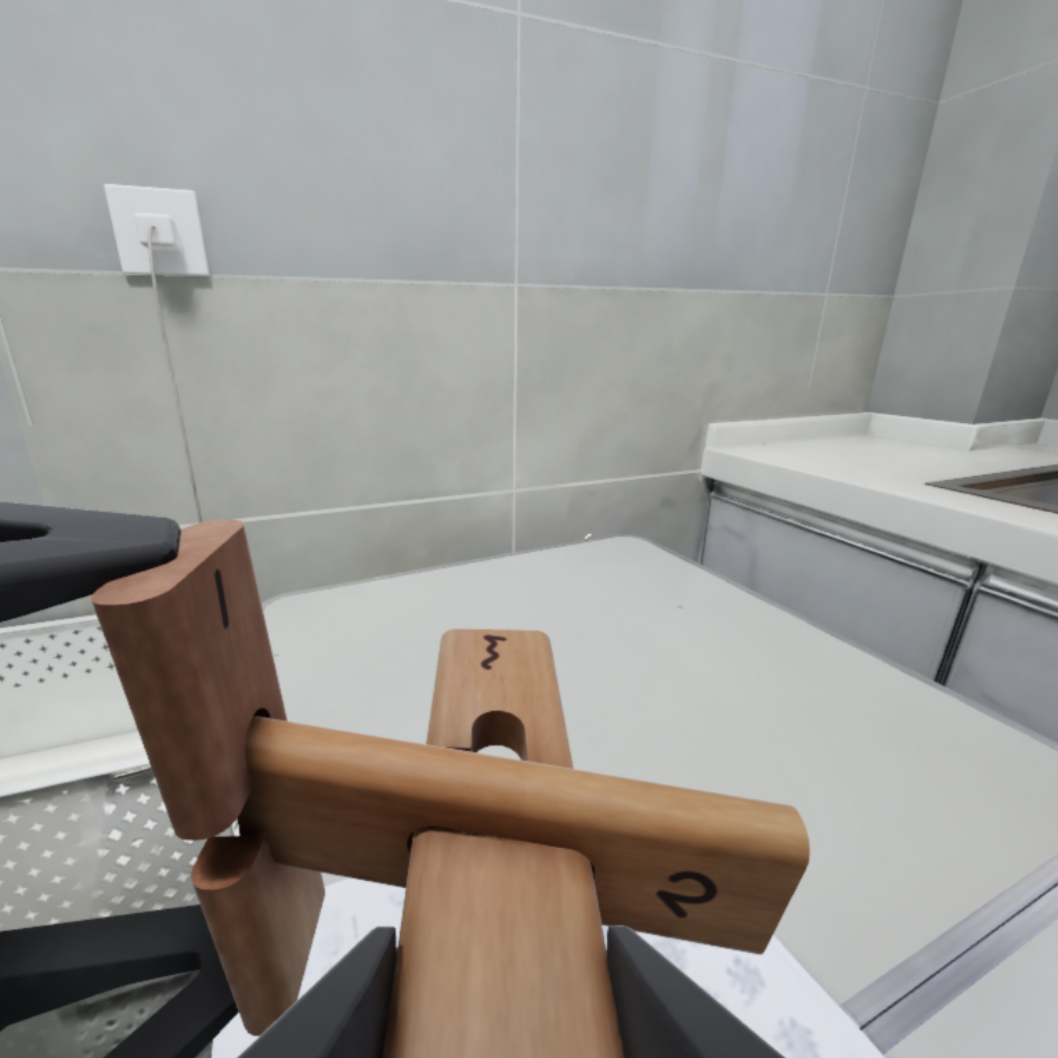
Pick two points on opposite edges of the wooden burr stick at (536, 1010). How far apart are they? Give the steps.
True size ≈ 2.7 cm
Edge pixels: (393, 991), (617, 1021)
Size in the image = √((617 − 393)² + (1021 − 991)²) = 226 px
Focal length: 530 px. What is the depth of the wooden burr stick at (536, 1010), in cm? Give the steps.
Distance = focal length × true size / size in the image = 530 × 2.7 / 226 = 6.3 cm
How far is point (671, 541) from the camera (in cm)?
99.4
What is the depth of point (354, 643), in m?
0.571
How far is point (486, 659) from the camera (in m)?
0.124
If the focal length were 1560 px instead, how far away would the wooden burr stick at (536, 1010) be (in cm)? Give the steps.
Distance = focal length × true size / size in the image = 1560 × 2.7 / 226 = 18.6 cm
